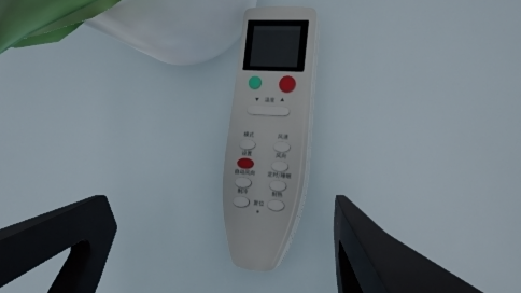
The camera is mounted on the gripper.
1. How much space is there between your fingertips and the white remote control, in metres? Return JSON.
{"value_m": 0.059}
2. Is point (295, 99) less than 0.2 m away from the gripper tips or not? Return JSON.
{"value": true}
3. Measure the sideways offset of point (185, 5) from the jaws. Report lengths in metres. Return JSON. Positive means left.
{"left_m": 0.022}
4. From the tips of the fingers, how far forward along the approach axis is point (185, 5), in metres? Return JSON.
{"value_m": 0.068}
